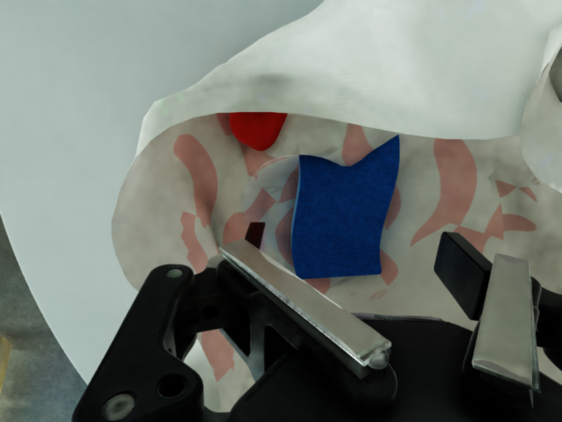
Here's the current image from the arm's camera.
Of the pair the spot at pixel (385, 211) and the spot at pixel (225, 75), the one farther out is the spot at pixel (385, 211).
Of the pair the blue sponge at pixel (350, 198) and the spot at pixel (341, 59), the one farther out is the blue sponge at pixel (350, 198).
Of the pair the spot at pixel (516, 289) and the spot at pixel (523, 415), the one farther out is the spot at pixel (516, 289).
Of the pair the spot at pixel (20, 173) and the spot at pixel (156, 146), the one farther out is the spot at pixel (20, 173).
